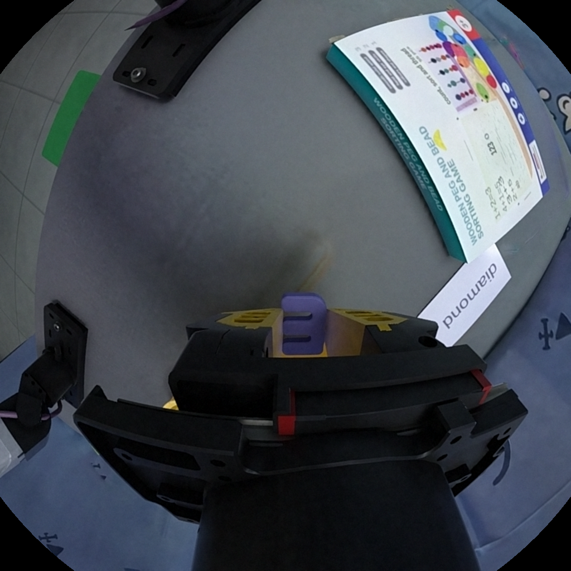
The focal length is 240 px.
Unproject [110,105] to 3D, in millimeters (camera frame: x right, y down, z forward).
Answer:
(-171, -176, 149)

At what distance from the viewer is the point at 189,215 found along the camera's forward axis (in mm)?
192

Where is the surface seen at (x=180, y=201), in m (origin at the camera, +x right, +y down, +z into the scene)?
(-0.090, -0.072, 0.187)

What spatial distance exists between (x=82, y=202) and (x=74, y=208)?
0.046 feet

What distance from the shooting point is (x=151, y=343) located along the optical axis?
239 millimetres

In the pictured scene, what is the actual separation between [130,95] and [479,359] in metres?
0.29

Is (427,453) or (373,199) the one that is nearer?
(427,453)

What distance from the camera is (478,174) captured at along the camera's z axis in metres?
0.14

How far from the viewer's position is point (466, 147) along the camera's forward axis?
137 millimetres

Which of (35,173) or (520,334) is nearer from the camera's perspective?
(520,334)

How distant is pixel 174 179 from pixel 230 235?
7.1cm

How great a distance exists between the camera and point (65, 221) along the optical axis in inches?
7.41

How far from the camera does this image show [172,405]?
0.19 meters

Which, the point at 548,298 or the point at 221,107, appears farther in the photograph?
the point at 548,298

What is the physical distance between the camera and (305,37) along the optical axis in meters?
0.13

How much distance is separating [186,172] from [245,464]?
0.21 meters

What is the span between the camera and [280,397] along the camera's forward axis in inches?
1.46
